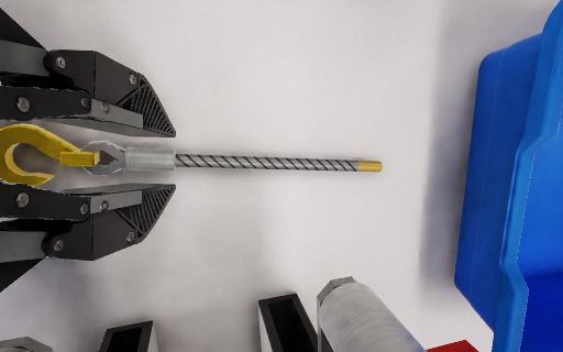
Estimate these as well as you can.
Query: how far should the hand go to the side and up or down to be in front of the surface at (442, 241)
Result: The sideways and vertical offset from the gripper's axis to the surface at (442, 241) is 0.198 meters to the right and 0.064 meters down.
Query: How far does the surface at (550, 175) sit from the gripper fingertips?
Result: The surface at (550, 175) is located 0.313 meters from the end effector's fingertips.
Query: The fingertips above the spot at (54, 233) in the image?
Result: Yes.
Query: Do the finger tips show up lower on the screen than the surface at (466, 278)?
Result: No.
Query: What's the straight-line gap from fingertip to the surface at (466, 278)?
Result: Distance from the fingertips to the surface at (466, 278): 0.246 meters.
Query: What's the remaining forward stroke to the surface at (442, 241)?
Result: Projected onto the approach axis, the distance from the fingertips to the surface at (442, 241) comes to 0.099 meters.
